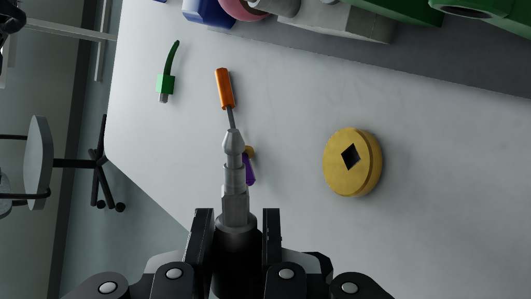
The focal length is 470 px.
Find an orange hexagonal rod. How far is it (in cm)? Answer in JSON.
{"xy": [227, 94], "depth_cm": 46.4}
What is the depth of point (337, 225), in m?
0.346
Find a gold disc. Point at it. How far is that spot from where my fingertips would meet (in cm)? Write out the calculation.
Where the fingertips would meet: pixel (238, 228), depth ≈ 19.0 cm
Gold disc: pixel (339, 155), depth ≈ 33.1 cm
Forward = object depth − fingertip depth = 33.1 − 19.0 = 14.1 cm
Right of the fingertips ≈ 6.3 cm
Down from the fingertips ≈ -2.7 cm
Distance = √(forward² + right² + down²) = √(14.1² + 6.3² + (-2.7)²) = 15.7 cm
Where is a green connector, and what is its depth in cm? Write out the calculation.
Location: (163, 80)
Edge pixels: (162, 103), (169, 49)
Span in the image = √((169 − 162)² + (103 − 49)²) = 54 px
Physical span ≈ 6.5 cm
Distance from the camera = focal length × physical span / span in the image = 470 × 6.5 / 54 = 56.6 cm
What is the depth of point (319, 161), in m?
0.366
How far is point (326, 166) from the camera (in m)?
0.341
